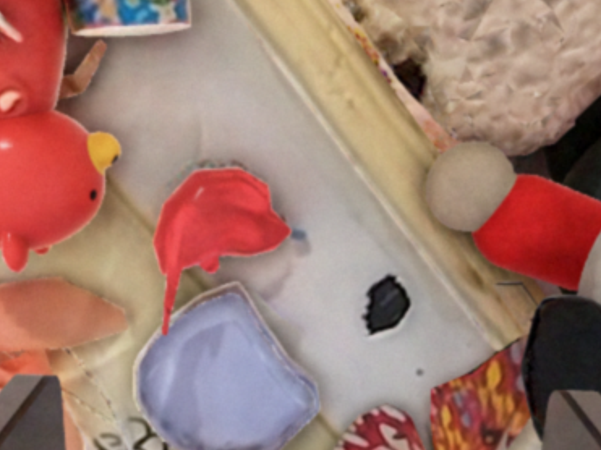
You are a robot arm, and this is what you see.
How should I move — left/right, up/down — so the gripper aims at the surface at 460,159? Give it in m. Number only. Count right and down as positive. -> (0.070, -0.017)
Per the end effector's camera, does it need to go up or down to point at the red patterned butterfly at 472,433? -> down
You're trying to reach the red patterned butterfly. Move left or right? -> right
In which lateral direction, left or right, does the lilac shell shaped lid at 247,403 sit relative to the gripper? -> left
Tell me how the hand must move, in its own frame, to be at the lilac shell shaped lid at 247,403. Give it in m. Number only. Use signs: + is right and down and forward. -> (-0.025, 0.105, 0.244)
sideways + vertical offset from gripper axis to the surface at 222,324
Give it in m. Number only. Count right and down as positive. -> (-0.037, 0.063)
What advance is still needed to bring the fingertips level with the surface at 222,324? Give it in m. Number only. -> 0.243
